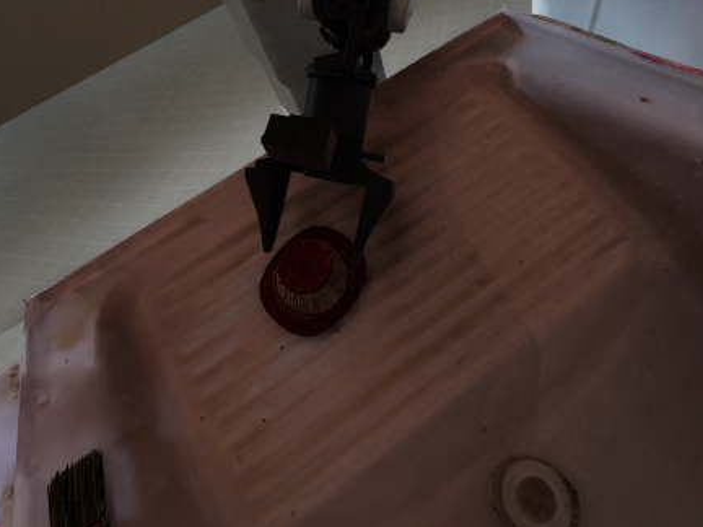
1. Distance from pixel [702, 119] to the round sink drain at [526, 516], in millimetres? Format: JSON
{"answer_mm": 405}
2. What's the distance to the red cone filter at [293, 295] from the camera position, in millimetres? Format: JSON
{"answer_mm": 374}
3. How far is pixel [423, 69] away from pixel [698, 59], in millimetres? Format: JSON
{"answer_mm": 310}
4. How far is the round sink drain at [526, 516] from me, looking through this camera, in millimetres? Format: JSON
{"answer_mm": 477}
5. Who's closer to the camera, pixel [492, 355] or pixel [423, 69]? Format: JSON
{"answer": "pixel [492, 355]"}
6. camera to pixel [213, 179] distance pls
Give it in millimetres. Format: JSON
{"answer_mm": 1762}
